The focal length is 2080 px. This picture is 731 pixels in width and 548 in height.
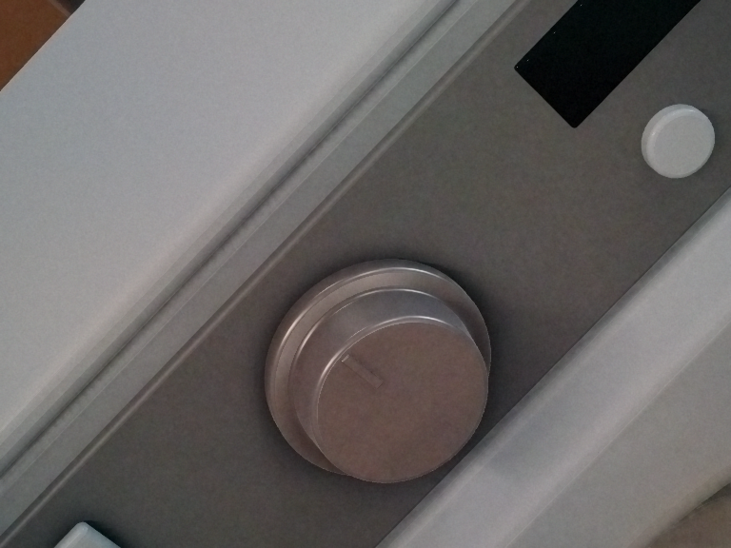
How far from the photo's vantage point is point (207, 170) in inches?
16.80

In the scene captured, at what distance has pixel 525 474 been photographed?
1.503 feet

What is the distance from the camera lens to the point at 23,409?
42.4cm

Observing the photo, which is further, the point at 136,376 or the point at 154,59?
the point at 154,59

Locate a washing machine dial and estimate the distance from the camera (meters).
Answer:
[401, 328], 0.421 meters

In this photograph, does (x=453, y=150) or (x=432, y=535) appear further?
(x=432, y=535)

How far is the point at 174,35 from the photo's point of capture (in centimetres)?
48.3

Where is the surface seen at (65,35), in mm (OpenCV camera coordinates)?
(-77, -61, 533)

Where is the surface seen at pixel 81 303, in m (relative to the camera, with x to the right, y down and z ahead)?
(-0.059, 0.006, 0.430)

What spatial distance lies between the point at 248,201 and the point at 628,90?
8.4 cm

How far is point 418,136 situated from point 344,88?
0.78 inches

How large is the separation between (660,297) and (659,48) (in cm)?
5.8

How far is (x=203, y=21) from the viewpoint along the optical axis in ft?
1.56

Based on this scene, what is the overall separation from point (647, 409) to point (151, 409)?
0.11 metres

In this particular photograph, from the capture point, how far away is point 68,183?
18.63 inches

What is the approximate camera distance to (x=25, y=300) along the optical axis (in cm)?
45.0

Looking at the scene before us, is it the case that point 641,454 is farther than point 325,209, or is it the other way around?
point 641,454

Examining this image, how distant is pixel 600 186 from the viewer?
44.4 centimetres
